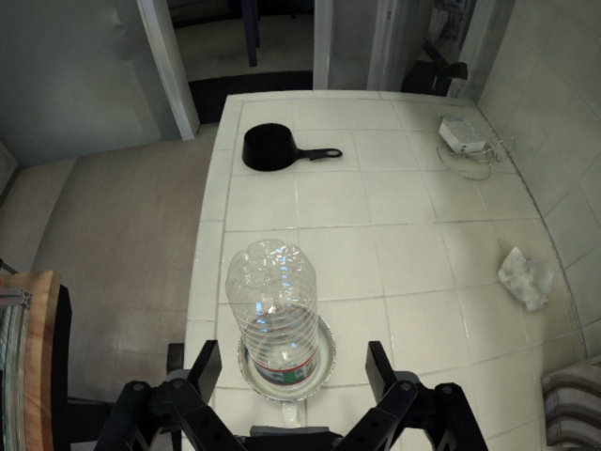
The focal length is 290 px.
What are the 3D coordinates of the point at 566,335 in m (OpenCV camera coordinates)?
(0.429, 0.178, 0.311)

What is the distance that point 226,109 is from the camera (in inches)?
23.06

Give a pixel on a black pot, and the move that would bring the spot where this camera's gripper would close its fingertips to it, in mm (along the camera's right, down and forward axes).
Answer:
(276,139), offset (-34, -210, 290)

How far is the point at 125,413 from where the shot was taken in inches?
3.40

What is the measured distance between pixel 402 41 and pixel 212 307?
153.9 cm

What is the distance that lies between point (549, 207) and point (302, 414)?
0.540m

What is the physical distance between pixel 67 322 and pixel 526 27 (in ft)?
3.631

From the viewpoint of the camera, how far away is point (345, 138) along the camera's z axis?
0.530 meters

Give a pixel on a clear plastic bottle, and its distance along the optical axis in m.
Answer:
(278, 349), 0.197 m

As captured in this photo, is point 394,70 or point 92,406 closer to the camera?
point 92,406

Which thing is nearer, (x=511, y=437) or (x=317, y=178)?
(x=511, y=437)

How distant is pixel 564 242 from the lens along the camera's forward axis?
37.0 centimetres

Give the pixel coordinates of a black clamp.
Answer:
(439, 69)

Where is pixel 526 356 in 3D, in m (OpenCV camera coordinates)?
(0.326, 0.189, 0.306)

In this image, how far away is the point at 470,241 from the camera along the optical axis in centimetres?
41.0

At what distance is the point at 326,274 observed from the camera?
0.389 metres

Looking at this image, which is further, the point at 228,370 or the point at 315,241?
the point at 315,241

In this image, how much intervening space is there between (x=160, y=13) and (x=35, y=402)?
1.699 meters

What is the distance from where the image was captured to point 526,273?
0.339 m

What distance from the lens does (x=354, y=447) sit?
0.252ft

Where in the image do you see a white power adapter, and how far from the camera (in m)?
(469, 141), 0.481 m
